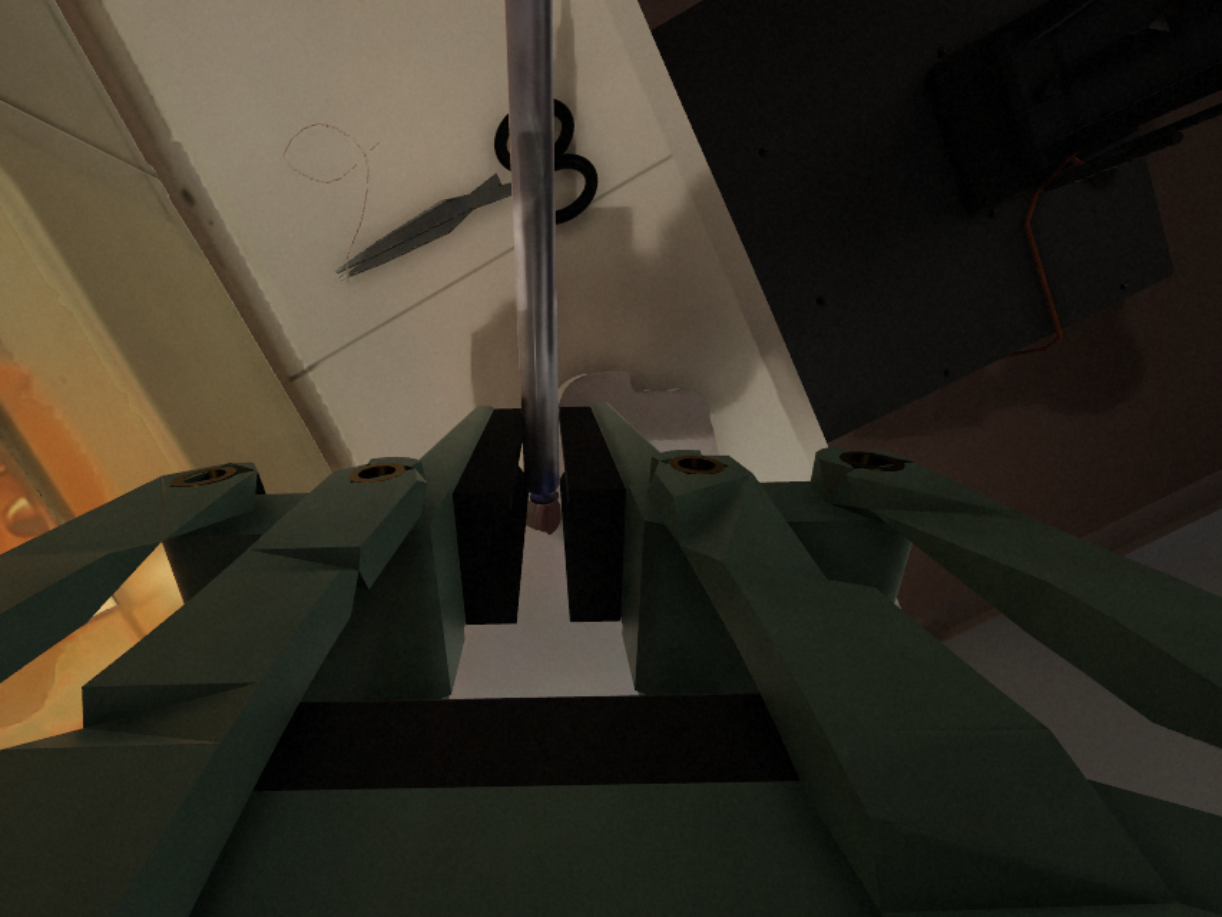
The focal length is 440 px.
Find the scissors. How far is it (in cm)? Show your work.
Pixel: (466, 204)
Opposite edges: (341, 279), (501, 182)
Size in pixels = √((501 - 341)² + (279 - 182)²) = 187 px
True size ≈ 7.6 cm
Distance from the camera = focal length · true size / size in pixels = 440 · 7.6 / 187 = 17.9 cm
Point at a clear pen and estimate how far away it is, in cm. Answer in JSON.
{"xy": [529, 197], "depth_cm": 8.2}
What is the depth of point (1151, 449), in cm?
94.7
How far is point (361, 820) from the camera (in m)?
0.020
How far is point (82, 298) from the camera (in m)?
0.115
